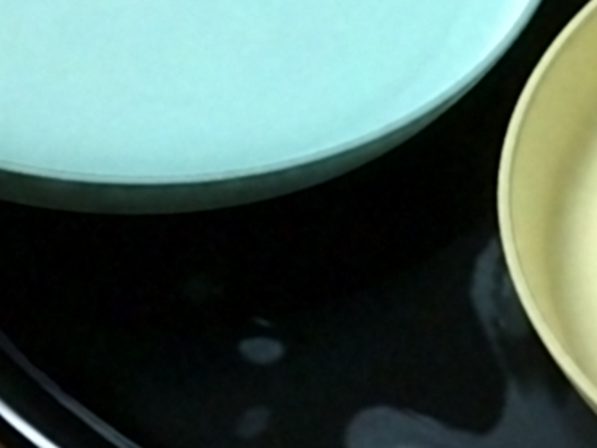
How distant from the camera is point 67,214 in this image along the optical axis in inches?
22.59

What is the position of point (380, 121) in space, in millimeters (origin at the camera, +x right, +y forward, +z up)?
(16, 579, 20)

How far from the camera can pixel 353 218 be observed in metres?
0.57

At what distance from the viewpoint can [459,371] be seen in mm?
545

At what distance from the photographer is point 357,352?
1.800ft

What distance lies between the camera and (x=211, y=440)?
1.762 feet

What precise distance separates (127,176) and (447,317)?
0.07 m

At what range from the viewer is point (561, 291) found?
544 millimetres

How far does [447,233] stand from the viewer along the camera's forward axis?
1.858 ft

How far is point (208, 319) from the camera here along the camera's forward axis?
555 millimetres

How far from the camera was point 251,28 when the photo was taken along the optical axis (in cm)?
59.1

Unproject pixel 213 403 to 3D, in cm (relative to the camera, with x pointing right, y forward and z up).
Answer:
(-1.5, 54.2, -3.3)

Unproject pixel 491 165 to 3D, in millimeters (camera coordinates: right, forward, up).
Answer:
(37, 577, 11)

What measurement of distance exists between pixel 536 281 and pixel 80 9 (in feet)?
0.37
